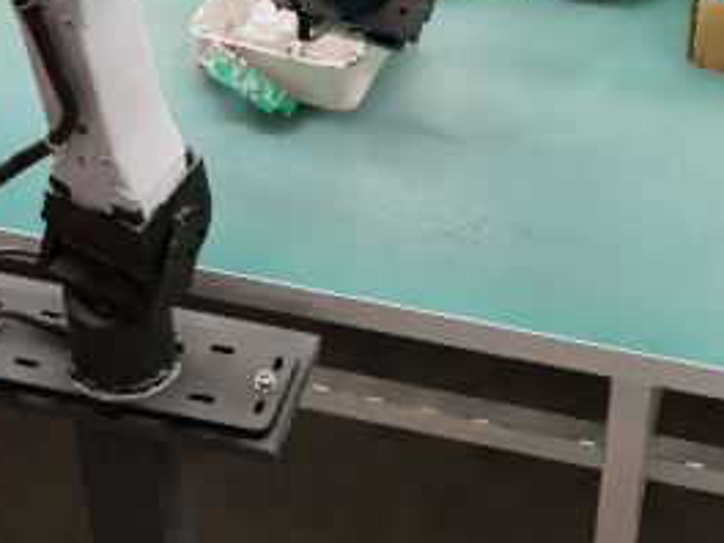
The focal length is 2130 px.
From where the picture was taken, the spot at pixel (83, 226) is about 1.2 m away.
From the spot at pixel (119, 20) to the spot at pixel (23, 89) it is 0.4 m.
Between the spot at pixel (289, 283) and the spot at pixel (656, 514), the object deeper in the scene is the spot at pixel (656, 514).
